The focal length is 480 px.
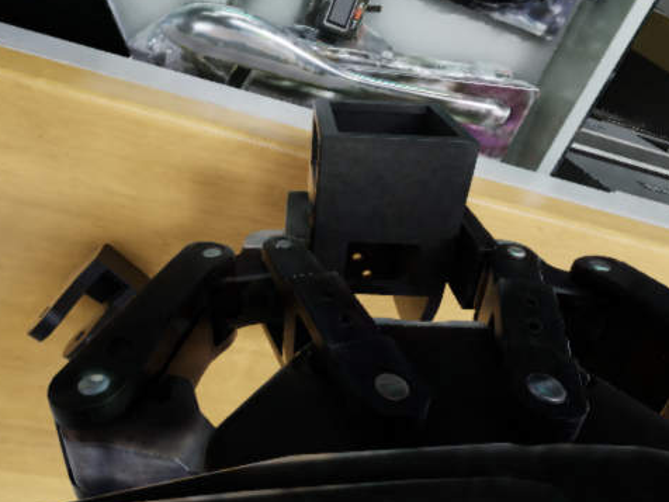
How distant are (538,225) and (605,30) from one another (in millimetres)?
149

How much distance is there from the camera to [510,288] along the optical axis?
108 mm

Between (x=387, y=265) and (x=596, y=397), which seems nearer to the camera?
(x=596, y=397)

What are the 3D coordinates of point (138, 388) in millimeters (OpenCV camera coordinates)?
(-35, 24, 81)

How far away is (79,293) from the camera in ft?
0.657

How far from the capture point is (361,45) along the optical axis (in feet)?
1.038

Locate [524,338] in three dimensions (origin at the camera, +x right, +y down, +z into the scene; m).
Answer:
(0.035, 0.016, 0.093)

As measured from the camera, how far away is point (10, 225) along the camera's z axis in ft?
0.682

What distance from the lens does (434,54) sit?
1.106 feet

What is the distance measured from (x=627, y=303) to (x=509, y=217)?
0.123 meters

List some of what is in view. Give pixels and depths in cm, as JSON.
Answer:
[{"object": "shiny silver utensil", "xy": [217, 23], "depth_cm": 27.6}]

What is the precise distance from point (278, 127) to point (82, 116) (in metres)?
0.084

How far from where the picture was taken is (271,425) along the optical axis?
7.5 cm

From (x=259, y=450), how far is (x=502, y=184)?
8.67 inches

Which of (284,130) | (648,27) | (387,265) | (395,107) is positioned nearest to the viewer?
(395,107)

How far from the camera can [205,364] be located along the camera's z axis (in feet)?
0.369

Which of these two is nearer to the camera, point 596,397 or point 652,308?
point 596,397

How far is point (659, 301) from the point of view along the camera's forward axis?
11.4 cm
